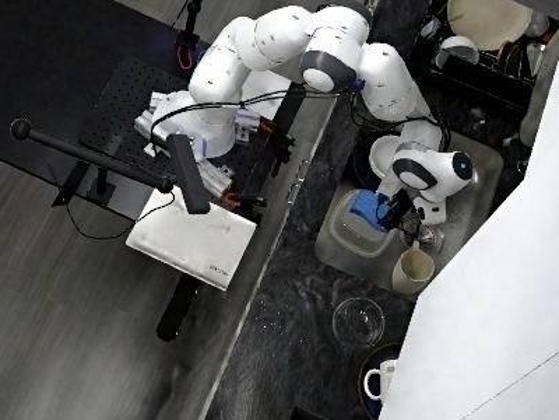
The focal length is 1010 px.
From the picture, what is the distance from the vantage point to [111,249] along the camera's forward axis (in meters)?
3.34

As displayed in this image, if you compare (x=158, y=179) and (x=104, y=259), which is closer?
(x=158, y=179)

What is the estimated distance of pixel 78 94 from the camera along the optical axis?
2717mm

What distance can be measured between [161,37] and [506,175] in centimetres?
102.7

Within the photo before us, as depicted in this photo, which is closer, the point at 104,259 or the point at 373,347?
the point at 373,347

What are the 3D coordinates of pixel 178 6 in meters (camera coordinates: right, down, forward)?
(-0.383, -0.769, 3.815)

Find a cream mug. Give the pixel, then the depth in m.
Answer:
(411, 277), 2.698 m

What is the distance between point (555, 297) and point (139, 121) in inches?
65.59

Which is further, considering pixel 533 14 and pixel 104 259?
pixel 104 259

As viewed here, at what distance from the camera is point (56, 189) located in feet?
11.13

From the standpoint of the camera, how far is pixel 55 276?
326.0cm

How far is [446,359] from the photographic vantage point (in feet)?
5.12

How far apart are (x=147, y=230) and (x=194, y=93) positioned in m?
0.44

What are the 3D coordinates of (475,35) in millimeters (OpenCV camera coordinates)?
(529, -469, 2748)

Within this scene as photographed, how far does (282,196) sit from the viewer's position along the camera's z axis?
3552 mm

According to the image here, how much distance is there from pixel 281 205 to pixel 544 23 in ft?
3.85

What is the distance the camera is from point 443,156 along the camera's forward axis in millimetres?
2351

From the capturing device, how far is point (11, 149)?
8.559ft
